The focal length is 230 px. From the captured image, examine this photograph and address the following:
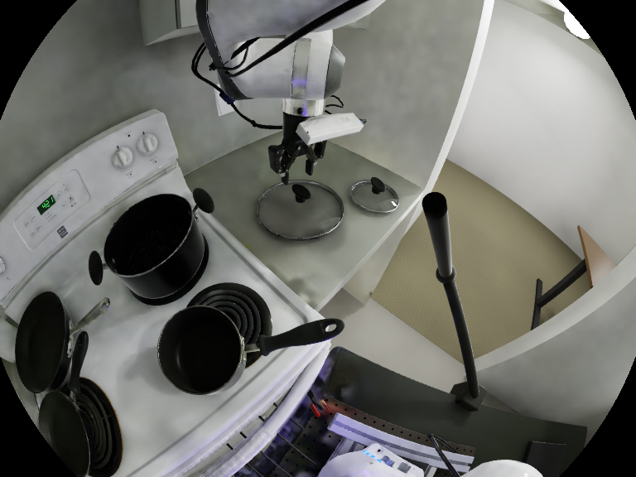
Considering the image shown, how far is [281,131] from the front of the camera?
928 mm

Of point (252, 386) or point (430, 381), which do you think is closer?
point (252, 386)

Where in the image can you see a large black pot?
(134, 227)

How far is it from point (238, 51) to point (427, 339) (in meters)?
1.579

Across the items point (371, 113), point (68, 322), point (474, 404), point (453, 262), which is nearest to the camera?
point (68, 322)

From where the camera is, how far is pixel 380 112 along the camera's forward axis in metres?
0.662

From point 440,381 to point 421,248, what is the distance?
40.62 inches

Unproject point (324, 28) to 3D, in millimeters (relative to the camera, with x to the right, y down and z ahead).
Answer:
(4, -136, 108)

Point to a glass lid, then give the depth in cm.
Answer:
(314, 204), 58.1 cm

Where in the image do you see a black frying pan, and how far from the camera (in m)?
(67, 321), 0.284 m

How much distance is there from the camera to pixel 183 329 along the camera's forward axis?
0.357 metres

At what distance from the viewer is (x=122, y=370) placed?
0.987 ft

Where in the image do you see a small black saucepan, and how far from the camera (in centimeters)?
(204,333), 37.3 centimeters

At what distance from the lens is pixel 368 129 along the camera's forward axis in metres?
0.732

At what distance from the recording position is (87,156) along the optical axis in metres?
0.326

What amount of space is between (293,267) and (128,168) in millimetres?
481

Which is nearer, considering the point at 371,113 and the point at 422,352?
the point at 371,113

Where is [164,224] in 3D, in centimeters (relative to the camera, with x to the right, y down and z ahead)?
(-40.2, -3.8, 52.0)

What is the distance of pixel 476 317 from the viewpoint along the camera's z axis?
4.465ft

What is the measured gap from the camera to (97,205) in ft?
1.266

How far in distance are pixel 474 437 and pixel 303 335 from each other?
0.592m
